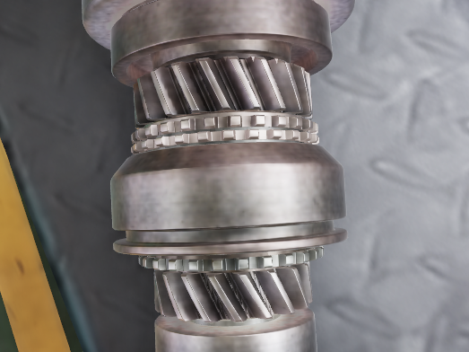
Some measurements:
how to center the jaws on the long gear shaft? left or right, up or down, how much right: 1.0cm, up: 1.6cm
Tell me which way, left or right, the TCP should go for the point at (121,65). left
How deep is the long gear shaft relative to the fingertips, in the gripper's pointing direction? 3.8cm
